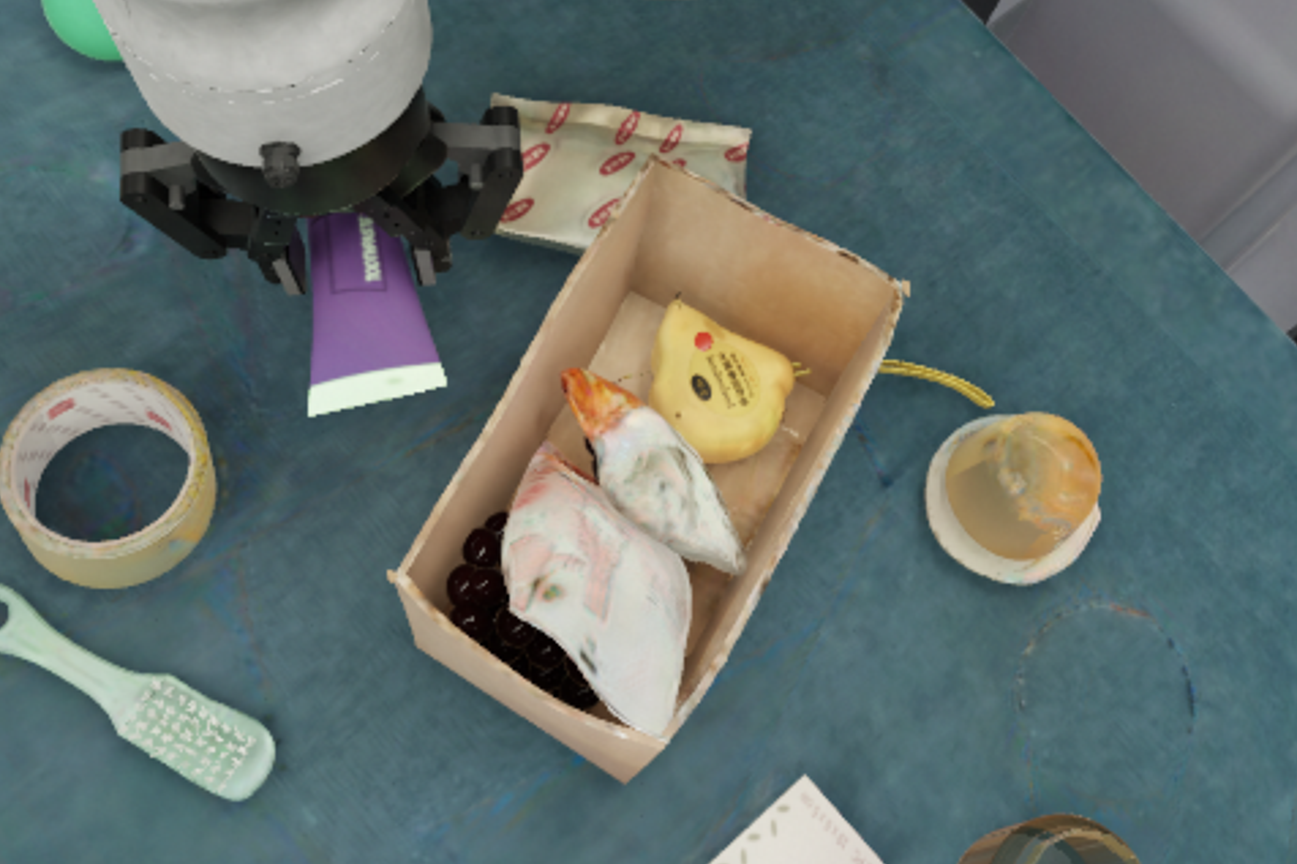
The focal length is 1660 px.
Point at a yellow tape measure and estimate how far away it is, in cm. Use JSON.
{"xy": [701, 393], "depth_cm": 83.0}
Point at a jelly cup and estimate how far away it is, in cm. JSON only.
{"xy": [1023, 519], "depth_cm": 82.2}
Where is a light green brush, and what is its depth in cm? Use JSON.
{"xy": [235, 764], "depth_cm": 76.0}
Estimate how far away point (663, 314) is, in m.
0.883
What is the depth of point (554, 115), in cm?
89.8
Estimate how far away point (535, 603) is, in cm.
66.1
